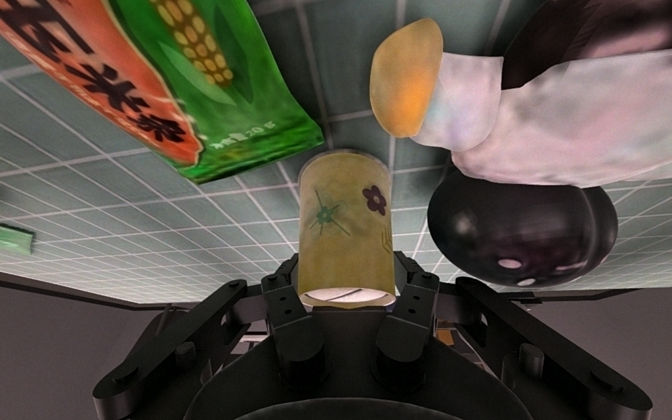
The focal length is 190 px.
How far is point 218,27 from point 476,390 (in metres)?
0.13

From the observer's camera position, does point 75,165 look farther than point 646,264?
No

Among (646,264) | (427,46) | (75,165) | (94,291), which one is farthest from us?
(94,291)

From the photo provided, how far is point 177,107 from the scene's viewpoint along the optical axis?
0.270ft

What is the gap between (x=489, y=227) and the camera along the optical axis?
0.09 m

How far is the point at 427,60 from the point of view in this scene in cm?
6.6

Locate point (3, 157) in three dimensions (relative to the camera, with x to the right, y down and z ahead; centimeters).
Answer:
(-23.2, -3.7, 13.6)

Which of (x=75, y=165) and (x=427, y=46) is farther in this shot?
(x=75, y=165)

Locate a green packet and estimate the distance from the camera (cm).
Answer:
(7, 234), 21.7 cm

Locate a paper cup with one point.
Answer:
(350,267)

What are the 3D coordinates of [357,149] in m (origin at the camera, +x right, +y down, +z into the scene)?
(0.014, -0.040, 0.127)

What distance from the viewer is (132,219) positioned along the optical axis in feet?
0.65

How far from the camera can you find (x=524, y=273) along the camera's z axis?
0.09 m

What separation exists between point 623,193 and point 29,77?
1.291ft

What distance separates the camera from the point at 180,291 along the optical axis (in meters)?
0.43

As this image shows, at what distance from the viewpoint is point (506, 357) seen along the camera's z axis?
0.207 ft

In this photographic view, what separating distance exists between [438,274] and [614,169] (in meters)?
0.29

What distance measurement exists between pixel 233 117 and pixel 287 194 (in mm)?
80

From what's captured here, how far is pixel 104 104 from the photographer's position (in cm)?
8.3
